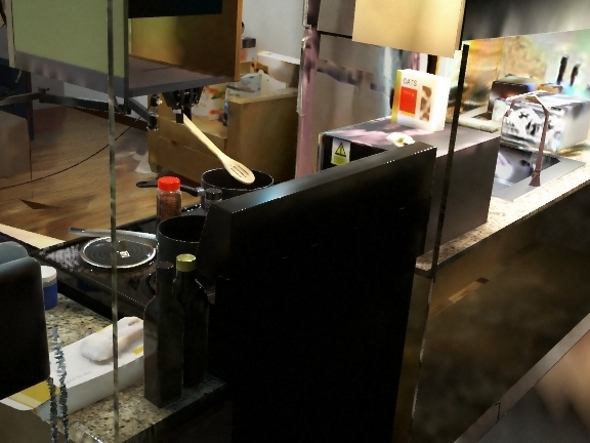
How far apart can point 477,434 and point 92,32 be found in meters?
2.142

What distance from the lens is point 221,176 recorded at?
2255mm

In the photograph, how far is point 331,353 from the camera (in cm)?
183.0

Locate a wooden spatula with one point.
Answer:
(227, 163)

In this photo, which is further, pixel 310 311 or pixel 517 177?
pixel 517 177

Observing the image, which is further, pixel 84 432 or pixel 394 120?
pixel 394 120

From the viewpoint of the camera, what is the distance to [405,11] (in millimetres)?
1906

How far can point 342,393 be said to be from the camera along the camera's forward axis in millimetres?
1932

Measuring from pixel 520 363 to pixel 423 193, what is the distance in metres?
1.428

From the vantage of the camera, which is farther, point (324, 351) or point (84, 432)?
point (324, 351)

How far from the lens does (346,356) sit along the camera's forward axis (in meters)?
1.895

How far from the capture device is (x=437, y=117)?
7.587 feet

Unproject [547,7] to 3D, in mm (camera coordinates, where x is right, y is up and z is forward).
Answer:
(736, 622, 2210)

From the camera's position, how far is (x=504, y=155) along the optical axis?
3.396 m

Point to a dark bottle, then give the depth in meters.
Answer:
(162, 383), 1.369 meters

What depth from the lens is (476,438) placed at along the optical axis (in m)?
2.739

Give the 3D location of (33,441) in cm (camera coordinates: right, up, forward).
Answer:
(-52.2, -43.8, 153.8)

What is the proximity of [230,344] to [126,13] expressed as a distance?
2.201ft

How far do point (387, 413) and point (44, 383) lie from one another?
1.120m
